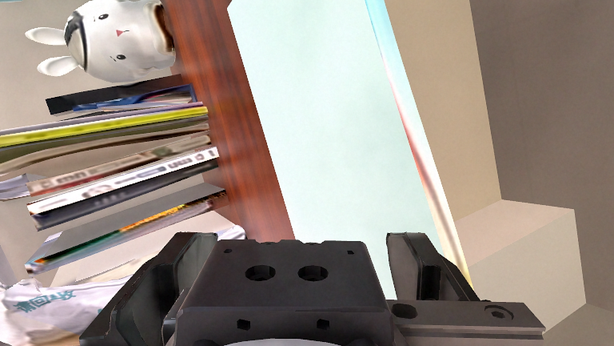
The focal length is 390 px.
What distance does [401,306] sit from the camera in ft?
0.285

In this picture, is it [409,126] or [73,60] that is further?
[73,60]

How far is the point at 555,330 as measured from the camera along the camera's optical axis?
887 mm

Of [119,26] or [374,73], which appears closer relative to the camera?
[374,73]

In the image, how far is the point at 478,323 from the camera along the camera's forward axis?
3.14 inches

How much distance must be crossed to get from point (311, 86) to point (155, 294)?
0.148 m

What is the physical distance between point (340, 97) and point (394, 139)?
4.2cm

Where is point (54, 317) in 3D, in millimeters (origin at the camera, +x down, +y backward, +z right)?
(162, -440, -284)

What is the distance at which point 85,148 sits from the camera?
19.09 inches

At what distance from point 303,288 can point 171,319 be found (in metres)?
0.031

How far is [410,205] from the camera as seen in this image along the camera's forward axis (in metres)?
0.182

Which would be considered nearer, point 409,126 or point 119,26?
point 409,126

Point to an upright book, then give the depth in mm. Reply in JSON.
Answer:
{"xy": [123, 224], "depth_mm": 535}

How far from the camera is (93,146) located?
1.602ft

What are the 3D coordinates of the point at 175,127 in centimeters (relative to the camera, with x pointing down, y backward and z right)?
(-6.1, -53.0, -17.8)

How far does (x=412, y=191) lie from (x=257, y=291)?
0.405 ft

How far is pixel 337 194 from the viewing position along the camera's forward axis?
243mm

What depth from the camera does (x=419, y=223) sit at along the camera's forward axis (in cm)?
18.1
